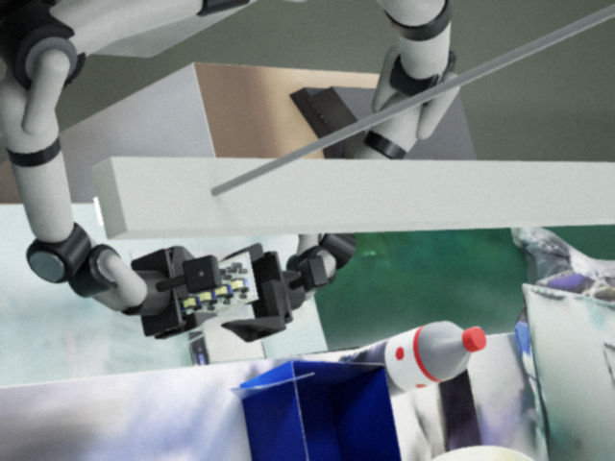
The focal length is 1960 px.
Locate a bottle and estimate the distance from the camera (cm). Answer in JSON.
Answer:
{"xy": [444, 346], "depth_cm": 226.1}

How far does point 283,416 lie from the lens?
7.182ft

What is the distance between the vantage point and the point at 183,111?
3275 mm

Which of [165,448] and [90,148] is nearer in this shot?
[165,448]

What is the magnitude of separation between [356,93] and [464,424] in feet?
3.304

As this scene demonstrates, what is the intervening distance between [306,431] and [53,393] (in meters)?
0.373

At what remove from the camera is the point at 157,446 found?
6.977 feet

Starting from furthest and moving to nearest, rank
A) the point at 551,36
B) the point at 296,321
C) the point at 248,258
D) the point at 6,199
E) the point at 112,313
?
1. the point at 6,199
2. the point at 296,321
3. the point at 112,313
4. the point at 248,258
5. the point at 551,36

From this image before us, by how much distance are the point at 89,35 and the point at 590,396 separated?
3.072 ft

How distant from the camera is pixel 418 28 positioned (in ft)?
8.402

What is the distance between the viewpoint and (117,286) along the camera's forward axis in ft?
7.967

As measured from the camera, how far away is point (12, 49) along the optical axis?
7.218 ft

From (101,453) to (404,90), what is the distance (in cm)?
91.7

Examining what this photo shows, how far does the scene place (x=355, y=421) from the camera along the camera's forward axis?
2.320 meters

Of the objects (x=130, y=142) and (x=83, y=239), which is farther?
(x=130, y=142)

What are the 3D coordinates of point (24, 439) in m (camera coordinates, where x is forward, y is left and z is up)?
(1.998, 0.289, -0.213)

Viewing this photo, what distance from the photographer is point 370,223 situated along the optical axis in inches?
78.17

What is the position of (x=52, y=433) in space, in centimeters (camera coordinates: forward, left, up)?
(202.6, 26.4, -21.0)
